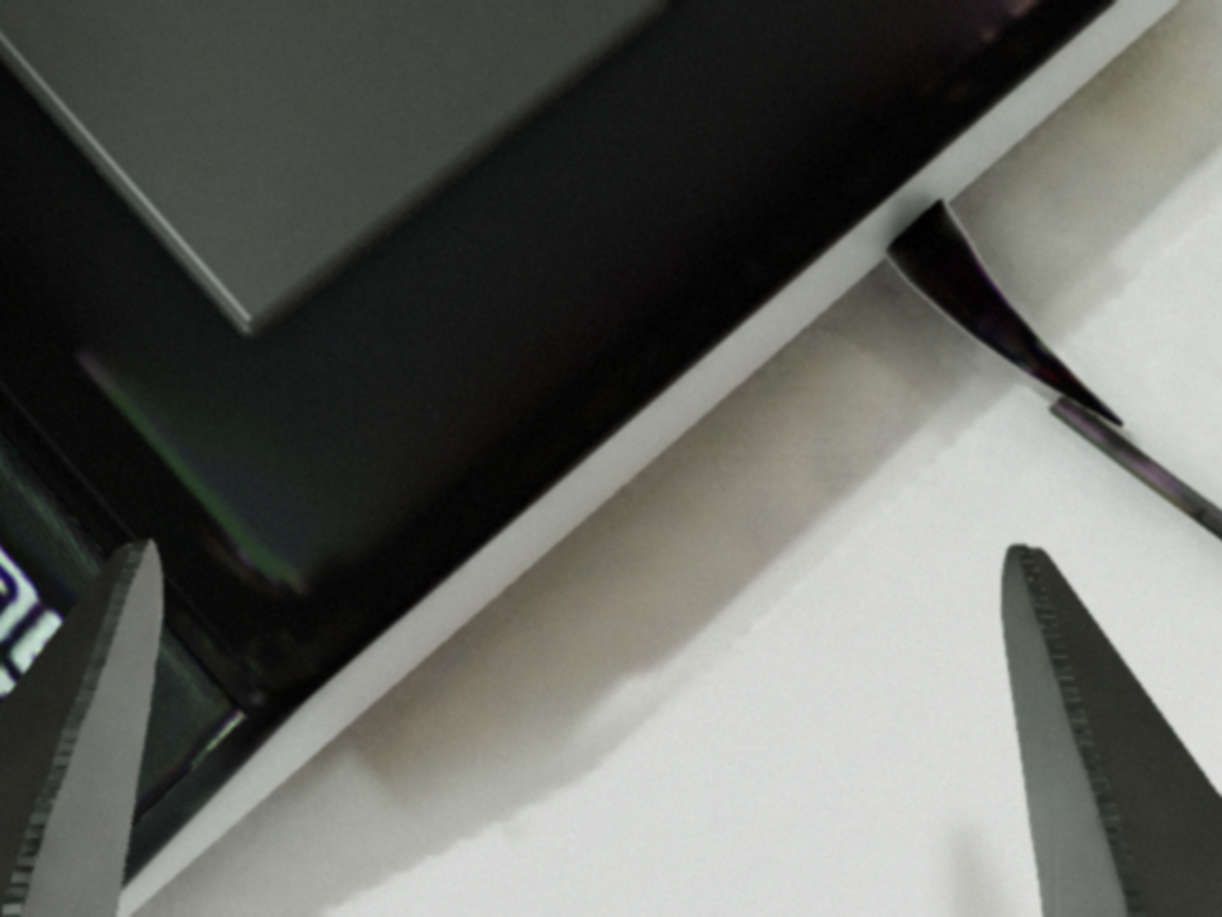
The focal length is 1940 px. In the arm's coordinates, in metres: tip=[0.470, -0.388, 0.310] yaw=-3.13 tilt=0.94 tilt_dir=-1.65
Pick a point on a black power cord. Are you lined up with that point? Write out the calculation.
Black power cord: at (949, 260)
Spot straight below the gripper: (452, 710)
Error right in the image ≈ 0.087 m
Error up in the image ≈ 0.079 m
Image right, in the arm's axes = (cos(yaw), sin(yaw)) = (cos(-3.13), sin(-3.13)) = (-1.000, -0.012)
Image up, in the arm's axes = (-sin(yaw), cos(yaw)) = (0.012, -1.000)
Move = error right × image right + error up × image up = 0.087 × (-1.000, -0.012) + 0.079 × (0.012, -1.000) = (-0.086, -0.080) m
New position = tip + move = (0.470, -0.388) + (-0.086, -0.080) = (0.384, -0.468) m
Length of the move = √((-0.086)² + (-0.080)²) = 0.117 m
Lined up (within 0.02 m)? 0.117 ≥ 0.02, so no
